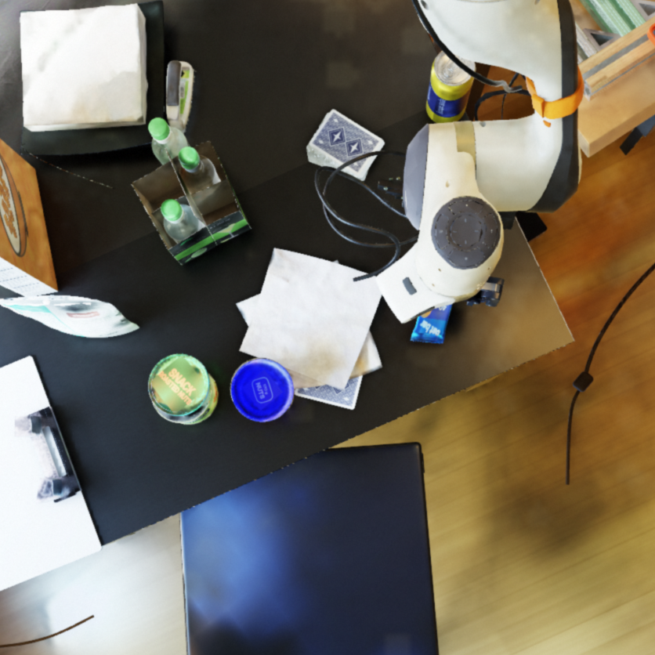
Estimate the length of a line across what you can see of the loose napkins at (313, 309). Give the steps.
Real size ≈ 16.7 cm
Edge pixels: (292, 370), (331, 261)
Size in pixels = √((331 − 292)² + (370 − 261)²) = 116 px
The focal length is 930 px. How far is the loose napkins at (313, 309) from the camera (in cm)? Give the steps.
Distance = focal length × real size / size in pixels = 930 × 16.7 / 116 = 133.9 cm
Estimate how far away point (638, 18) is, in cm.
125.6
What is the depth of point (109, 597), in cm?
207.4
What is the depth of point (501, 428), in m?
2.029
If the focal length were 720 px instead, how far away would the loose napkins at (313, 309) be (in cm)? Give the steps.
Distance = focal length × real size / size in pixels = 720 × 16.7 / 116 = 103.7 cm
